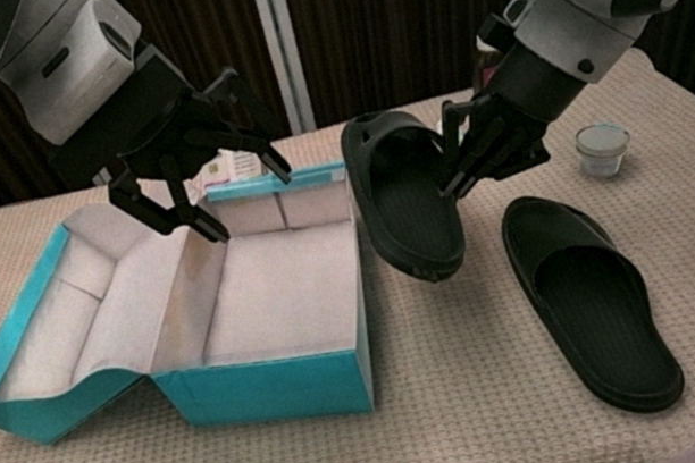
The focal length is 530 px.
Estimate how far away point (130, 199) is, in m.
0.405
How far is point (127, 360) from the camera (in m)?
0.606
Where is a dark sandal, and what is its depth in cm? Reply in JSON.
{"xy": [392, 157], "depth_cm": 65.2}
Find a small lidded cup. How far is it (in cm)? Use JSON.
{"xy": [592, 171], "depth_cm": 73.6}
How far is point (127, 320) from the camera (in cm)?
67.9
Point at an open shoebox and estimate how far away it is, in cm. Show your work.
Location: (303, 311)
Opposite edges: (3, 323), (361, 286)
Span in pixels = √((361 - 3)² + (323 - 286)²) = 360 px
Physical span ≈ 46.7 cm
Distance = focal length · physical span / span in pixels = 530 · 46.7 / 360 = 68.8 cm
